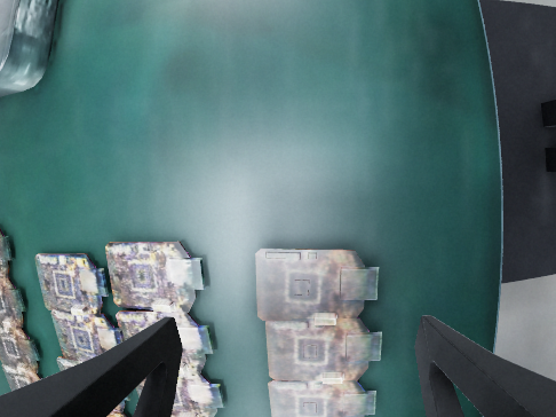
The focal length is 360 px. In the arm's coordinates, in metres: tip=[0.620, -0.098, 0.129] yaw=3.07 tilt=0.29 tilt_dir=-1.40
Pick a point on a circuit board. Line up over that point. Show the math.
Circuit board: pixel (280, 281)
Where the gripper would land: (311, 267)
Offset right in the picture ≈ -0.016 m
Offset up in the picture ≈ -0.007 m
Picture right, in the arm's axes = (cos(yaw), sin(yaw)) = (cos(3.07), sin(3.07)) = (-0.997, 0.072)
Picture up, in the arm's axes = (-sin(yaw), cos(yaw)) = (-0.072, -0.997)
Move = offset right * picture right + offset up * picture up = -0.016 * (-0.997, 0.072) + (-0.007) * (-0.072, -0.997) = (0.016, 0.006) m
Goal = tip + move = (0.620, -0.098) + (0.016, 0.006) = (0.636, -0.092) m
Length of the move = sqrt(0.016^2 + 0.006^2) = 0.017 m
Lined up to begin with (within 0.02 m)? 0.017 < 0.02, so yes
